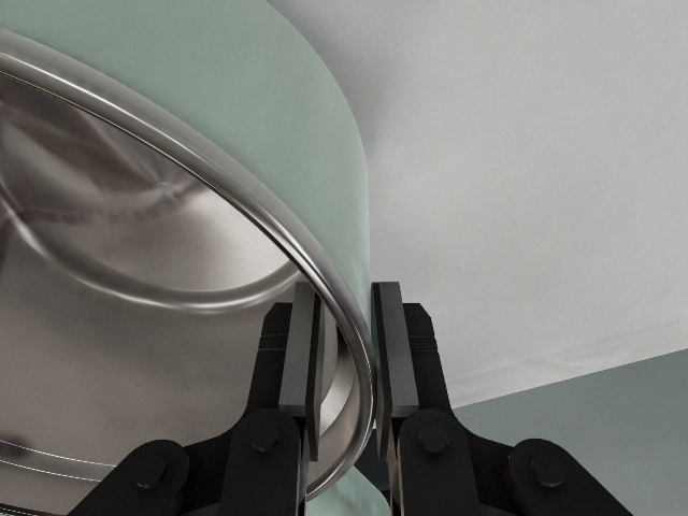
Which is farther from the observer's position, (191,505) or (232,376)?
(232,376)

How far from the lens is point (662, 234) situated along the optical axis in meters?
0.210

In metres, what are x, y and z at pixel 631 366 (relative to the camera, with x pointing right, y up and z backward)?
(0.933, -0.350, -1.492)

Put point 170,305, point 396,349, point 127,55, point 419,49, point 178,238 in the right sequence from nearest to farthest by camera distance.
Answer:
point 127,55, point 396,349, point 419,49, point 178,238, point 170,305

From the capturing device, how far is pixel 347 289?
82 mm

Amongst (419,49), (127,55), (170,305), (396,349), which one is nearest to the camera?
(127,55)

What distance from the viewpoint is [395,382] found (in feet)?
0.298

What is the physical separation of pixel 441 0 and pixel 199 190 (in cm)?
10.8

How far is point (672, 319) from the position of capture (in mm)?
245

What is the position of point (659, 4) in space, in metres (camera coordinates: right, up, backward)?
(0.103, 0.083, -0.151)

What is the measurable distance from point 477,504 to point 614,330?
0.723 ft

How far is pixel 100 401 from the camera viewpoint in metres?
0.175

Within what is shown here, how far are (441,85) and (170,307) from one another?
0.151 m

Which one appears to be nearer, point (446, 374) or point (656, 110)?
point (656, 110)

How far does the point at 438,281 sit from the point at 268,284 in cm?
8.7

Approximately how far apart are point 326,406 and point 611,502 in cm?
7.3

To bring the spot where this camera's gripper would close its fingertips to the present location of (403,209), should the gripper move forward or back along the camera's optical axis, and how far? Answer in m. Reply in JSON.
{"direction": "forward", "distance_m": 0.090}

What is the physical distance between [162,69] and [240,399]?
0.129m

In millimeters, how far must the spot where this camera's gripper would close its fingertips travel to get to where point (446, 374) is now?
188

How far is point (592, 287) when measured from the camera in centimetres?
23.3

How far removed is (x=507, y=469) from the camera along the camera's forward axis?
77 millimetres

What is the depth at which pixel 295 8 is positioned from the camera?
0.156 meters

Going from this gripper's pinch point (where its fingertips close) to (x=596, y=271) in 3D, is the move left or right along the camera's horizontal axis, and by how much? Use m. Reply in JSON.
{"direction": "right", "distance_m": 0.123}

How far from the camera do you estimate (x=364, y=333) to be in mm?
86

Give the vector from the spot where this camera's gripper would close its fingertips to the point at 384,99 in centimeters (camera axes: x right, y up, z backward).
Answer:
(1.5, 7.8, -5.9)

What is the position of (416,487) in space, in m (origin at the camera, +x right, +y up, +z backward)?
(0.012, -0.037, -0.074)
